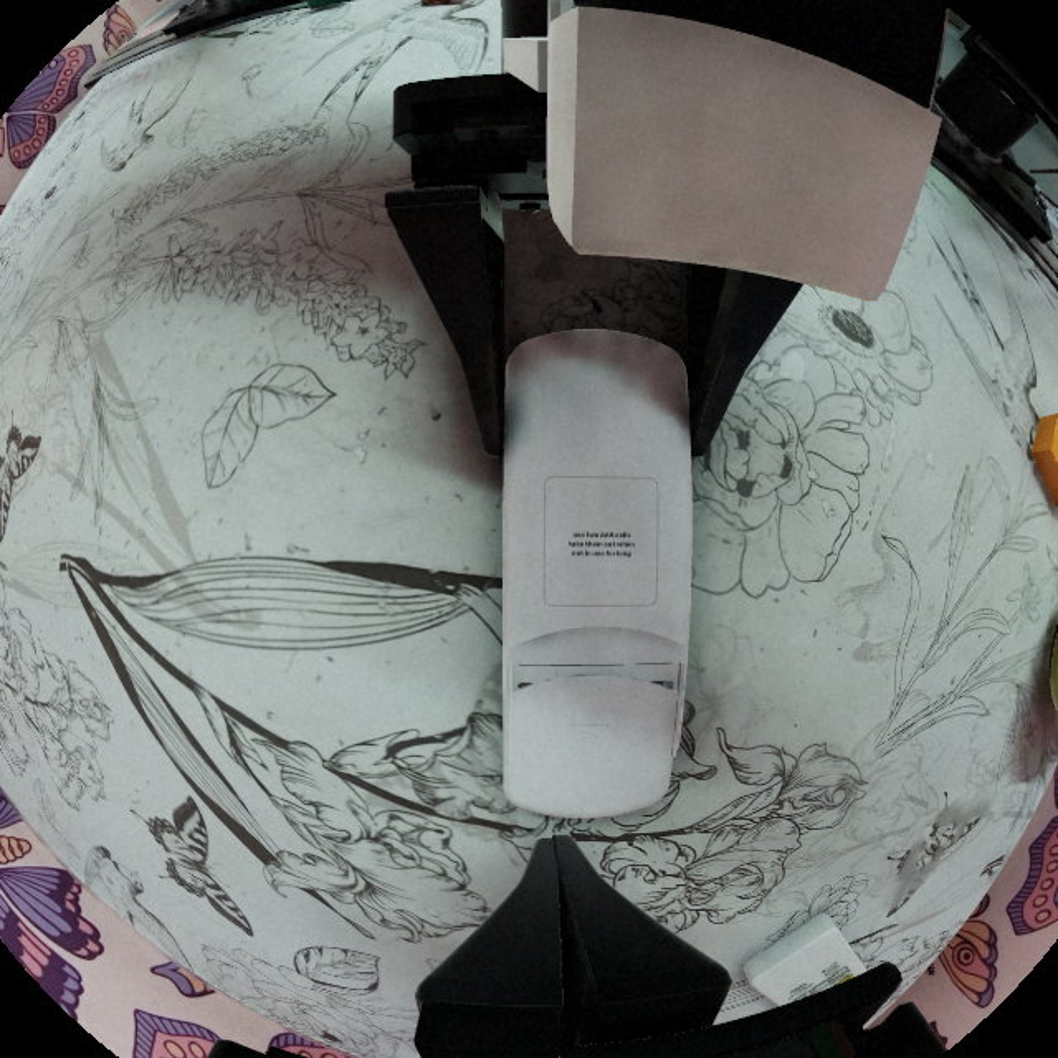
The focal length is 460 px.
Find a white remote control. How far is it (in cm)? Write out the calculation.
Pixel: (587, 428)
Endpoints: (502, 544), (692, 544)
Size in the image = 692 − 502 = 190 px
Actual size ≈ 5.5 cm
Distance from the camera = focal length × actual size ÷ size in the image = 460 × 5.5 ÷ 190 = 13.3 cm
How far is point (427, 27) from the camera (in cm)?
15.4
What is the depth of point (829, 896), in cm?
14.3
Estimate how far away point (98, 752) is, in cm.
15.4
